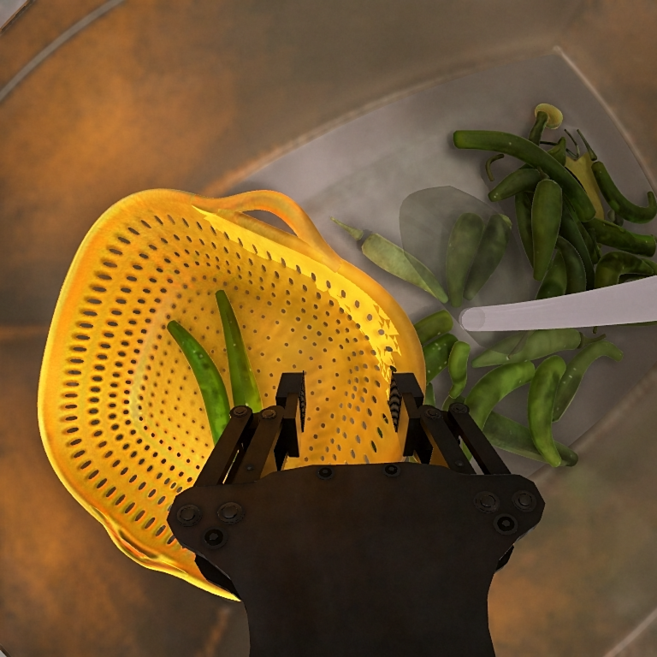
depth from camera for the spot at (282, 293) approx. 217 millimetres
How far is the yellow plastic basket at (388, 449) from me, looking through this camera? approx. 156 millimetres
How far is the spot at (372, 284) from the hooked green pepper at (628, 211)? approx. 269 millimetres
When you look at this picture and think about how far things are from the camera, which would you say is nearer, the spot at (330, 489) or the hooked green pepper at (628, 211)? the spot at (330, 489)
